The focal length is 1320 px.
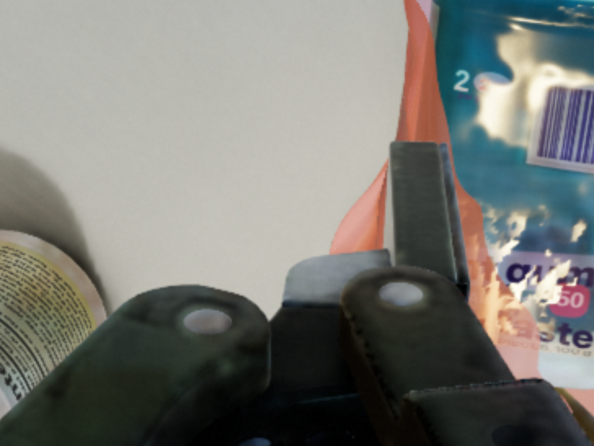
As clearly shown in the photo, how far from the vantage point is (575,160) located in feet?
0.902

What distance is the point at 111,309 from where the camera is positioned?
1.214ft

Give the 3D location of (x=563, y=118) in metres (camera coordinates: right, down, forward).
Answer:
(0.055, -0.022, 0.272)

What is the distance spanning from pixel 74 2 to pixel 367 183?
8.7 centimetres

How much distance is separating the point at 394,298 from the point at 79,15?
0.759ft

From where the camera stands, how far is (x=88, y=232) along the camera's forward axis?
0.362m

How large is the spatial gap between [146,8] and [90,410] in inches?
9.33

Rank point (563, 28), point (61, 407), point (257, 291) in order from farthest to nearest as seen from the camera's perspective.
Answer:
point (257, 291) > point (563, 28) > point (61, 407)

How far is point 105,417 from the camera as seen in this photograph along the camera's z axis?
0.345 ft

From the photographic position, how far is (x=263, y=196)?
345mm

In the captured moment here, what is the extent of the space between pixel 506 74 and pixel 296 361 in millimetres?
160

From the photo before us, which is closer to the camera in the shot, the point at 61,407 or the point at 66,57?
the point at 61,407

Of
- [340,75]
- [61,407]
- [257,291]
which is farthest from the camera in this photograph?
[257,291]

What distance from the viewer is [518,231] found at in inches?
11.18

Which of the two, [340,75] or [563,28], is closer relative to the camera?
[563,28]

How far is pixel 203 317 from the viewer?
0.389 ft

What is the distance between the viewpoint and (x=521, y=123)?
27.4 centimetres

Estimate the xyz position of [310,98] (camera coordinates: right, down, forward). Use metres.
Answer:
(0.003, -0.031, 0.330)

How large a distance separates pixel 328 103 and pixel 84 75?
6.5 centimetres

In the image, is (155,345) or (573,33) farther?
(573,33)

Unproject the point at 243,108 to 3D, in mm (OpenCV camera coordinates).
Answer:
(-13, -29, 336)

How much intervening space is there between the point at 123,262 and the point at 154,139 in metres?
0.038

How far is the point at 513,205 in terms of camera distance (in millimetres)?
282
